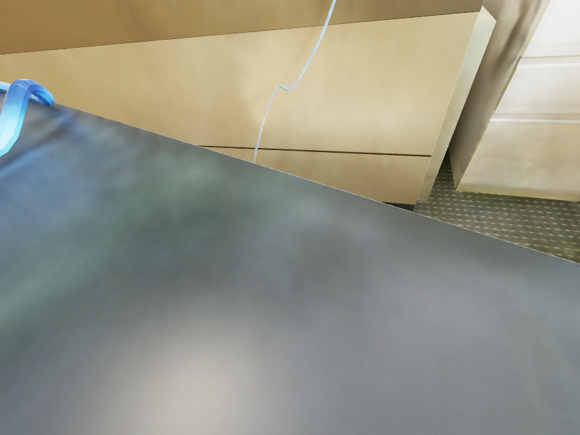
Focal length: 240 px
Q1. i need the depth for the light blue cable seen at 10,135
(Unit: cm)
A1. 9 centimetres

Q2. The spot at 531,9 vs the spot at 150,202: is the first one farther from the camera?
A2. Yes

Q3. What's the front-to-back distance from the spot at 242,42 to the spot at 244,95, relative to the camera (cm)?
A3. 10 centimetres

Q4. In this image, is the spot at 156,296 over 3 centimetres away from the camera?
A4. Yes

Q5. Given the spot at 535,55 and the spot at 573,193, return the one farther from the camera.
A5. The spot at 573,193

